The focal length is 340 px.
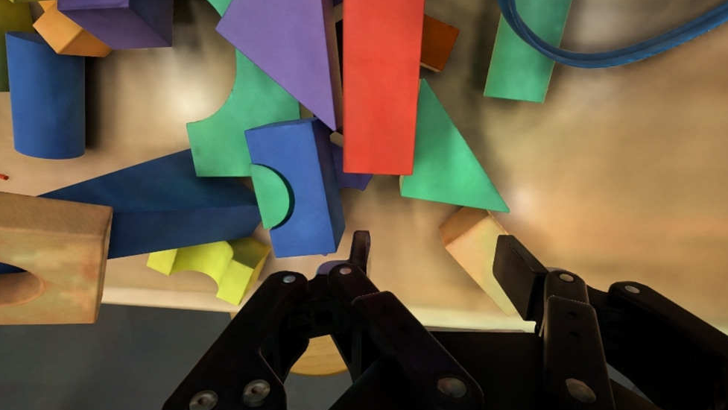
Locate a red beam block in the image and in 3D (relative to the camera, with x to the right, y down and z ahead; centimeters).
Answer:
(370, 57), at (0.3, -7.0, 16.1)

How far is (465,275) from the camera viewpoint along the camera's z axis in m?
0.280

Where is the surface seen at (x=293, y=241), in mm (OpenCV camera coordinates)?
(-40, 21, 195)

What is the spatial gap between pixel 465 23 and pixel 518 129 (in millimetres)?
80

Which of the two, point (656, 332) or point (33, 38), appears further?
point (33, 38)

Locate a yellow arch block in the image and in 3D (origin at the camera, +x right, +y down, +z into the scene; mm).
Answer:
(238,262), at (-91, 42, 248)

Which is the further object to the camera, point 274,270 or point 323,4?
point 274,270

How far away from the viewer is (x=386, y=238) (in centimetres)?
27.4

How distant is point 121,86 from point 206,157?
0.096m

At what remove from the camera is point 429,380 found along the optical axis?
0.222ft

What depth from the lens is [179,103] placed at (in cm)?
25.1

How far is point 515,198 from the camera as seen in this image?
25.5cm

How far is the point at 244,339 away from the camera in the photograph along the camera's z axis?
8.4cm

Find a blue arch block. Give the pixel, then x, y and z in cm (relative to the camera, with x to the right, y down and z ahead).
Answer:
(308, 227), at (-3.1, 1.3, 19.1)

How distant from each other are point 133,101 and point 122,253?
126 mm

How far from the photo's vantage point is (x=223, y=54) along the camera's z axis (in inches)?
9.33

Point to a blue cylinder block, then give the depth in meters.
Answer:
(62, 118), 0.233 meters

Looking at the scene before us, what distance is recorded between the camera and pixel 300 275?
0.372 feet

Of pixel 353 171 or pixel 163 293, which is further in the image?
pixel 163 293

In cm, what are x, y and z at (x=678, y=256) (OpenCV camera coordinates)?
(24.5, 4.0, 26.0)

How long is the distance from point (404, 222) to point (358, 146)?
109mm
